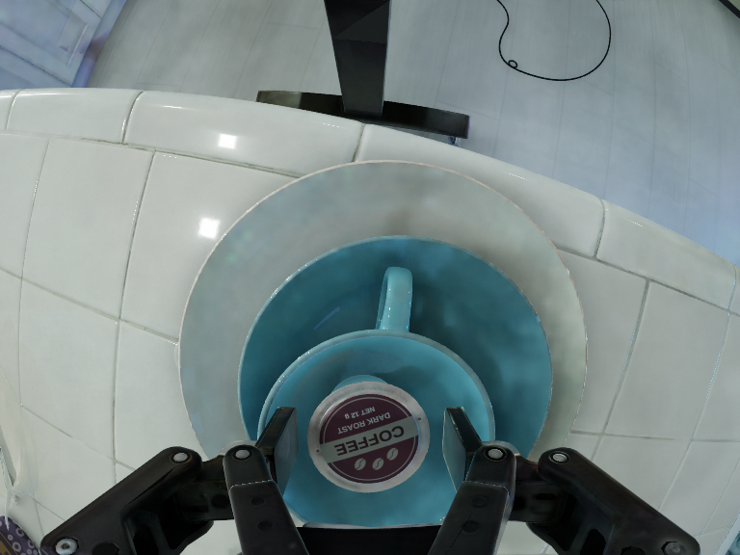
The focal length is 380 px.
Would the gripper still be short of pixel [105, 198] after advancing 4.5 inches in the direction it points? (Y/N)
N
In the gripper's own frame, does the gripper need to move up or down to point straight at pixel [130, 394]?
down
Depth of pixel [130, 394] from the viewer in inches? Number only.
8.3
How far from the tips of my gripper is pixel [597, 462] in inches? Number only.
7.5
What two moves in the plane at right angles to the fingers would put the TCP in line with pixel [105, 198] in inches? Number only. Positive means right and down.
[-6.9, -4.3]
